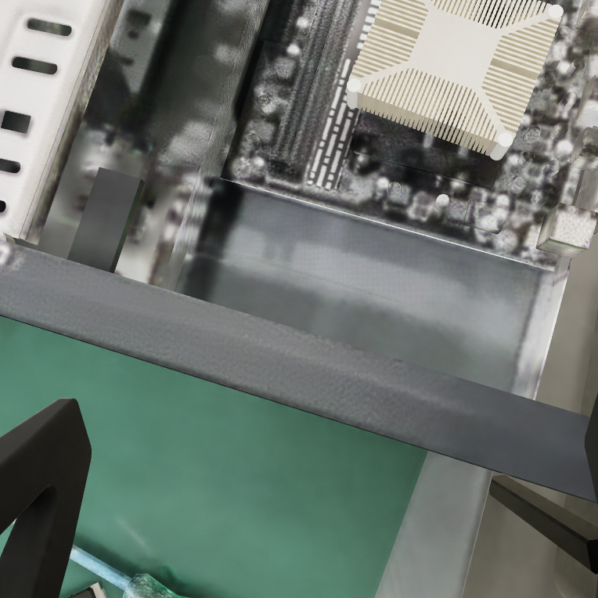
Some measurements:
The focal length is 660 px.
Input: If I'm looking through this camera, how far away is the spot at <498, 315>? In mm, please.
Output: About 336 mm.
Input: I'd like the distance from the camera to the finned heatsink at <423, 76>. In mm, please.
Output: About 292 mm from the camera.
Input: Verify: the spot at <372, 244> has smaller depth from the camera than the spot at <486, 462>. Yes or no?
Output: No
